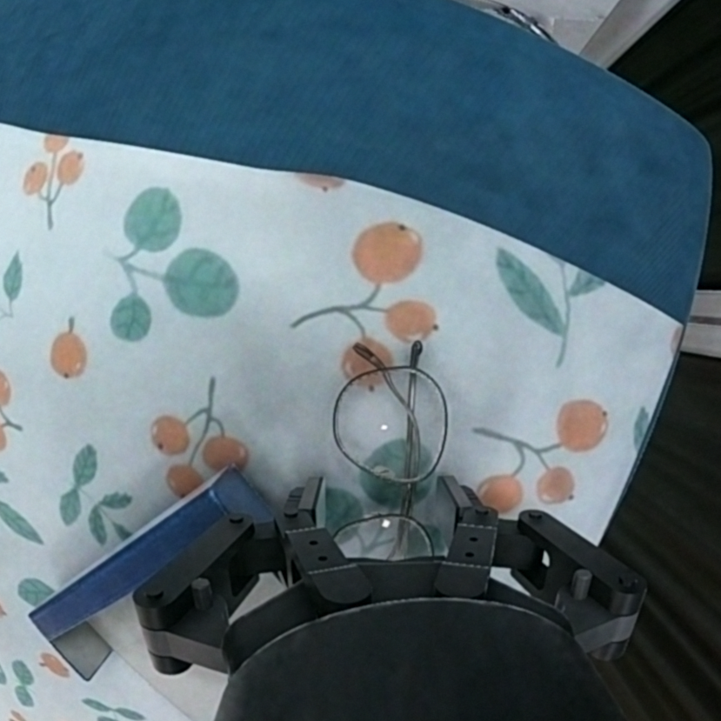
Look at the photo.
the eyeglasses located at column 423, row 416 depth from viewpoint (cm): 17.5
the surface at column 118, row 8 z-depth (cm): 17.1
the surface at column 612, row 373 z-depth (cm): 19.0
point-to-point distance the eyeglasses located at column 423, row 416–the surface at column 612, row 373 (cm): 10.0
the surface at column 130, row 152 distance to camera (cm): 17.5
depth to the surface at column 687, row 197 (cm): 18.2
true distance the surface at column 687, row 197 to the surface at column 101, row 294 (cm): 30.9
the surface at column 123, row 283 camera range (cm): 18.6
